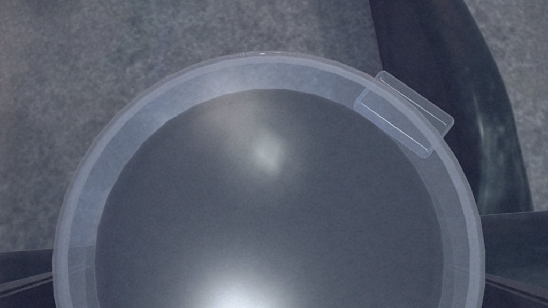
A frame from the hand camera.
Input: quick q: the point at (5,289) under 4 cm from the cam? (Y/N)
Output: N
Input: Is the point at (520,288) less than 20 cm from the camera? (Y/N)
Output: Y
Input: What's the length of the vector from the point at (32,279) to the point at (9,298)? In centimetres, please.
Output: I get 1.2 cm.
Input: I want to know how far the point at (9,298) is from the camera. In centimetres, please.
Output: I'd estimate 8.2 cm.
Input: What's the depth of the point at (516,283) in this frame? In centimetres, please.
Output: 9.0 cm from the camera.
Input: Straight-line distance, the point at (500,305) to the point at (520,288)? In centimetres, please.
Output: Roughly 0.5 cm.
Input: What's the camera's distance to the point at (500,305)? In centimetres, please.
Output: Its depth is about 8.7 cm.
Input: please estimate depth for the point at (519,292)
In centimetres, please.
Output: Close to 8.3 cm.
